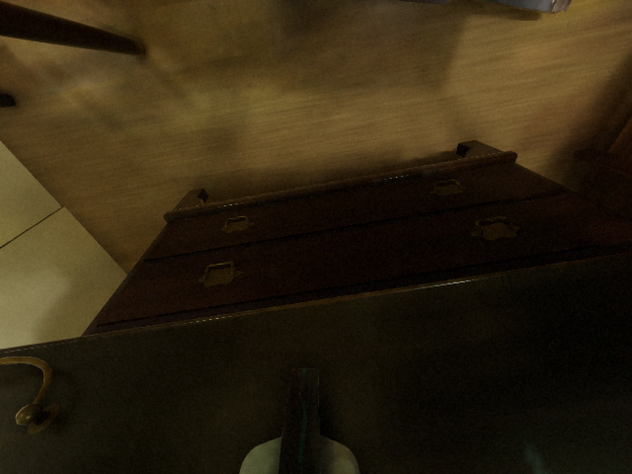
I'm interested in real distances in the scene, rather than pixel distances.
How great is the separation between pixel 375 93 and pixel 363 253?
0.504m

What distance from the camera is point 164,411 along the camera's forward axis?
0.361 ft

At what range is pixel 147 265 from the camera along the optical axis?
517mm

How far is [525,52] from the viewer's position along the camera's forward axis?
2.031 ft

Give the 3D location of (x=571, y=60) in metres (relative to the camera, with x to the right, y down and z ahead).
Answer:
(0.723, -0.499, 0.638)

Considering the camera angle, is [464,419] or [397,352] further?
[397,352]

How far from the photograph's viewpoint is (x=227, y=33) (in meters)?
0.552

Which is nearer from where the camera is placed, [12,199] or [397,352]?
[397,352]

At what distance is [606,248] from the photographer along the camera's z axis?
0.369 metres

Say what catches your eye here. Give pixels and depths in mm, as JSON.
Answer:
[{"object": "wooden furniture", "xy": [214, 232], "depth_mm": 579}]

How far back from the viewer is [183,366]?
0.126 metres

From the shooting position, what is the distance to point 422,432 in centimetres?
9.1

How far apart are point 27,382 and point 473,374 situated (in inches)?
9.61

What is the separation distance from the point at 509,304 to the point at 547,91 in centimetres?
94.4

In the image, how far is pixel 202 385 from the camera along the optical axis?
0.117 m

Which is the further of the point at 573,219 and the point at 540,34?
the point at 540,34

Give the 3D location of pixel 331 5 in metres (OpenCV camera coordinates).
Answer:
(0.036, -0.549, 0.535)

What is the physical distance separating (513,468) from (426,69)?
0.810m
